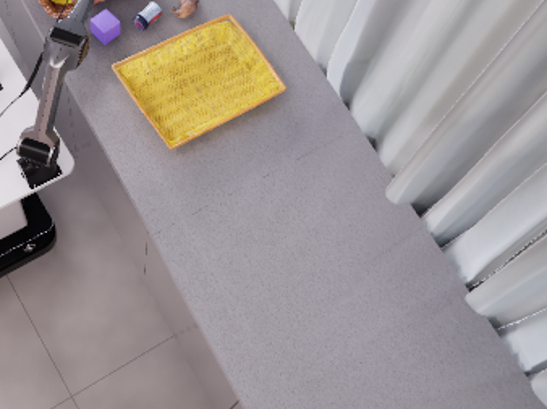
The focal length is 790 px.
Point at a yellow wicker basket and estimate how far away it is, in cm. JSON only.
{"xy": [266, 94], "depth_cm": 218.3}
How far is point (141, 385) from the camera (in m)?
2.671
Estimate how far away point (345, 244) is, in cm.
205.7
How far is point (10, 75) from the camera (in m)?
2.228
